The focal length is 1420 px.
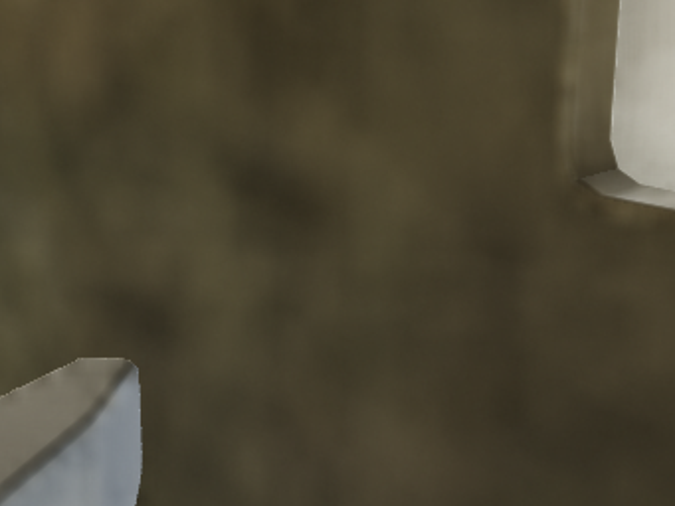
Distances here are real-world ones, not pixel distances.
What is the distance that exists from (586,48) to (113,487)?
49 millimetres

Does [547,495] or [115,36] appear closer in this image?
[547,495]

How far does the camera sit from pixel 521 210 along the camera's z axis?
116 millimetres

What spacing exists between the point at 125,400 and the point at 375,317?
3.3 cm

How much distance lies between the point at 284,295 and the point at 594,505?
0.122 ft

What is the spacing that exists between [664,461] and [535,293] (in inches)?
0.67

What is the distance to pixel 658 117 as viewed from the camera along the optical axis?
0.14 metres

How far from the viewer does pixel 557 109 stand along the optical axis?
0.11 meters

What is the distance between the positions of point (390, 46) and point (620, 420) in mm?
37

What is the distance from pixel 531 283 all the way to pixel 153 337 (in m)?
0.05

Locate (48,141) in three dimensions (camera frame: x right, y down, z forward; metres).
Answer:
(-0.031, -0.012, 0.157)

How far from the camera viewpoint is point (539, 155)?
113mm

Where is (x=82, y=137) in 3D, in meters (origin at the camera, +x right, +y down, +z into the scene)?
(-0.027, -0.012, 0.153)

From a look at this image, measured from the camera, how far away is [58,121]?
155mm

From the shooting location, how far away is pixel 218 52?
5.36 inches

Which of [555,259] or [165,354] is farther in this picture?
[165,354]

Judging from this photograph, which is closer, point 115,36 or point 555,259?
point 555,259

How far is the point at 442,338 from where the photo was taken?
124 millimetres

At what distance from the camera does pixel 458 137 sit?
119mm

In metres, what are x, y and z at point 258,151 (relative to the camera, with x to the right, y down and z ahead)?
(-0.007, -0.010, 0.135)

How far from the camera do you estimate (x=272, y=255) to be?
0.448 ft
